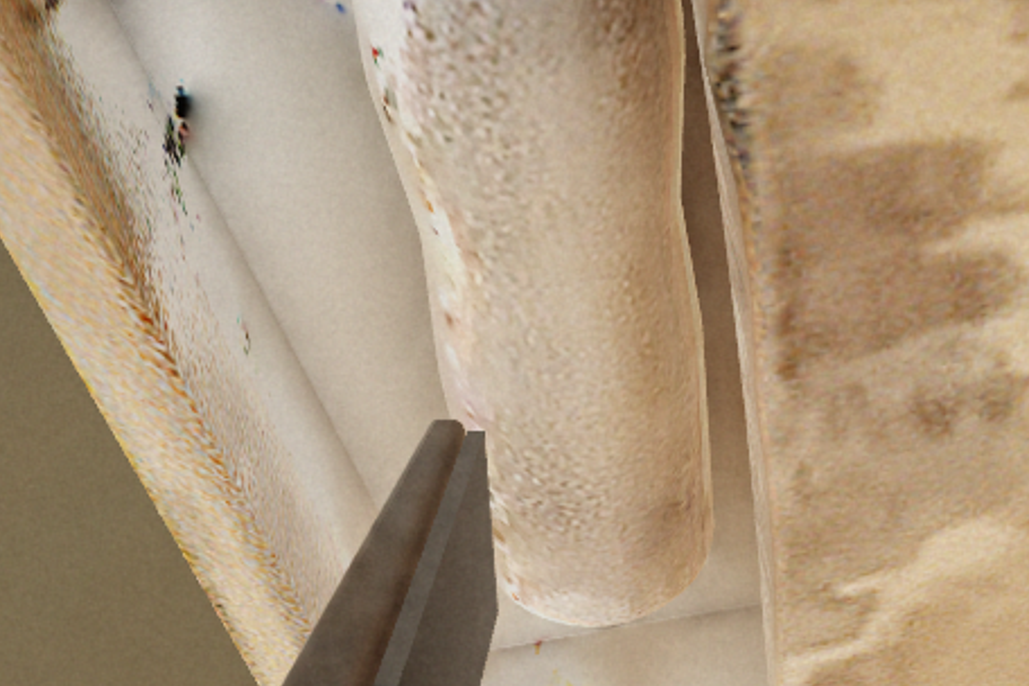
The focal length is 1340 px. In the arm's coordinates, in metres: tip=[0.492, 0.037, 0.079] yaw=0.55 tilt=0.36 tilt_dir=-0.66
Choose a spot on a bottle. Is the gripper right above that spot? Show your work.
Bottle: at (529, 80)
Going straight down, the gripper lands at: (667, 69)
Error right in the picture ≈ -0.024 m
Error up in the picture ≈ 0.007 m
Picture right, in the arm's axes = (cos(yaw), sin(yaw)) = (cos(0.55), sin(0.55)) = (0.853, 0.523)
Picture up, in the arm's axes = (-sin(yaw), cos(yaw)) = (-0.523, 0.853)
Move = error right × picture right + error up × picture up = -0.024 × (0.853, 0.523) + 0.007 × (-0.523, 0.853) = (-0.024, -0.007) m
Target = tip + move = (0.492, 0.037) + (-0.024, -0.007) = (0.468, 0.030) m
Distance to move = √((-0.024)² + (-0.007)²) = 0.025 m
Lined up (within 0.02 m)? 0.025 ≥ 0.02, so no
